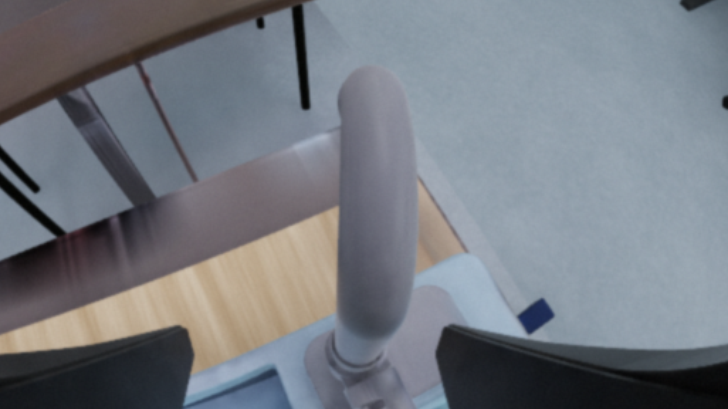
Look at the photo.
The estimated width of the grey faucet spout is 2 cm.
